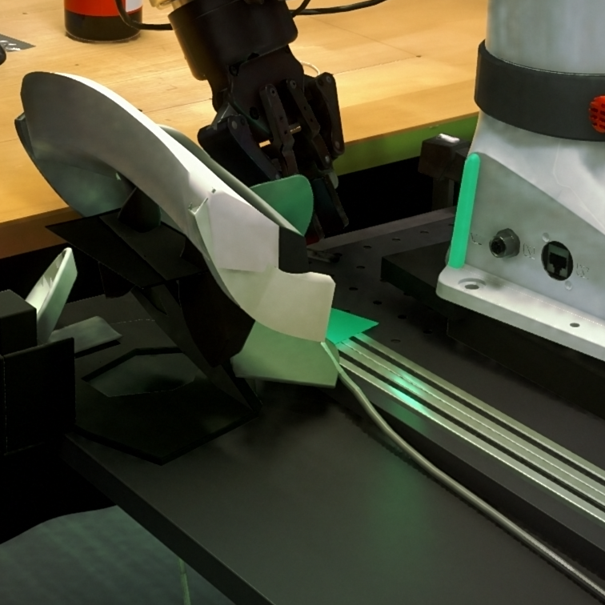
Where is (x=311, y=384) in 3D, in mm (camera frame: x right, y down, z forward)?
(5, 46, 1042)

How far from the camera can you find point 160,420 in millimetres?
1046

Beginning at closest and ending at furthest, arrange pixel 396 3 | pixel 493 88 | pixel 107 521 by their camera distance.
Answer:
pixel 493 88 → pixel 396 3 → pixel 107 521

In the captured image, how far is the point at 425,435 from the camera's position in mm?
1019

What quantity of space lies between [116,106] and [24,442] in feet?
0.68

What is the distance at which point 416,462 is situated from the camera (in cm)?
102.2

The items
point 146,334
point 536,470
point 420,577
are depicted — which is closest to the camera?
point 420,577

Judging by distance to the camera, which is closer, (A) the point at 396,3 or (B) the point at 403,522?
(B) the point at 403,522

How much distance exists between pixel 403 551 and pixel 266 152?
0.35 m

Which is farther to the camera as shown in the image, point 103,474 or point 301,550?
point 103,474

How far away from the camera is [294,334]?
988 mm

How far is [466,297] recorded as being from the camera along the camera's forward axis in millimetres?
1091

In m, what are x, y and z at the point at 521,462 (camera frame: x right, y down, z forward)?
(0.118, 0.087, 0.995)

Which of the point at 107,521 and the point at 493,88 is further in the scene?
the point at 107,521

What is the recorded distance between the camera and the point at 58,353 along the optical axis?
1.01 meters

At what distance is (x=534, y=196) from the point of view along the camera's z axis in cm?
106.4

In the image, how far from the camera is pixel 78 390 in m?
1.08

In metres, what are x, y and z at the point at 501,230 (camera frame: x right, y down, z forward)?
(0.118, -0.043, 1.090)

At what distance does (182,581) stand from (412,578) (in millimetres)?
415

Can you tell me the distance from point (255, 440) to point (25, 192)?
0.37 m

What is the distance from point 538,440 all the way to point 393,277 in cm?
18.3

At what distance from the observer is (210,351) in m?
1.00

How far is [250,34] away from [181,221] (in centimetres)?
28.2
